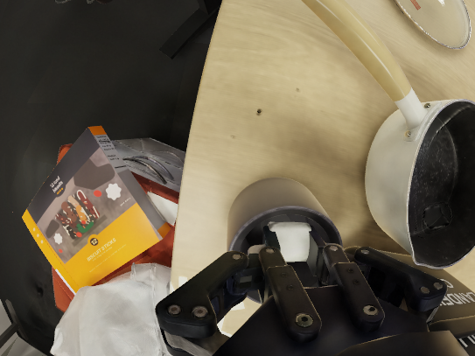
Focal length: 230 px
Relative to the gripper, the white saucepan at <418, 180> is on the right.
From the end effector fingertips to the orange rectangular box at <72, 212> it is 17.6 inches.
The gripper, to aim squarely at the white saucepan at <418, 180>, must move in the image up.
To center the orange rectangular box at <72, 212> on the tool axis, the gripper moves 15.4 inches to the left and 2.5 inches down.
